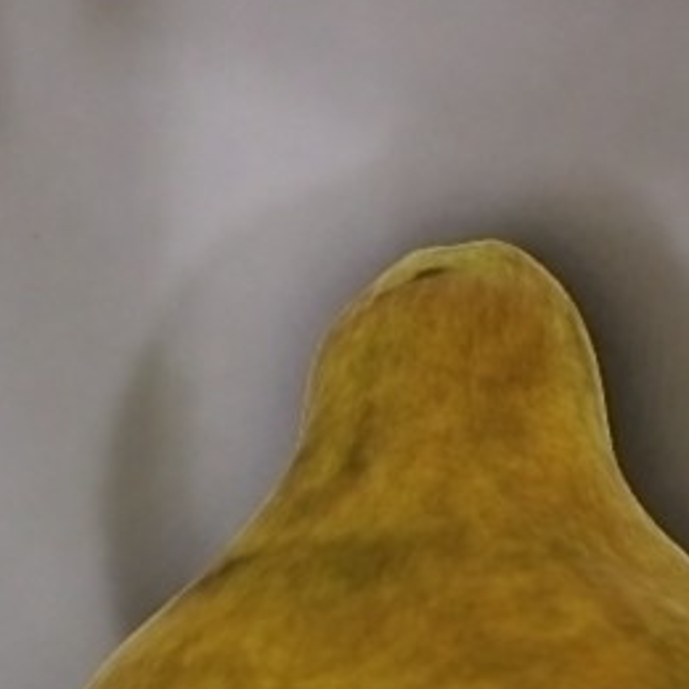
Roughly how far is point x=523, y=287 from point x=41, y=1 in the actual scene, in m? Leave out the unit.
0.07

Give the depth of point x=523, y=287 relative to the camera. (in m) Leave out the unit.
0.15

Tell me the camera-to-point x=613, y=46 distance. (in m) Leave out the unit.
0.17

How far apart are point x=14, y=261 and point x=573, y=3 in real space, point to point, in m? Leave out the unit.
0.07

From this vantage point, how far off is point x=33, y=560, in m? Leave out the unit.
0.18

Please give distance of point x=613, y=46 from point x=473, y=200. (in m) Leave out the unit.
0.02

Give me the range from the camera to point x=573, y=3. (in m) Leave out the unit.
0.17

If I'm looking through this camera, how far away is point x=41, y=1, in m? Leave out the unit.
0.18

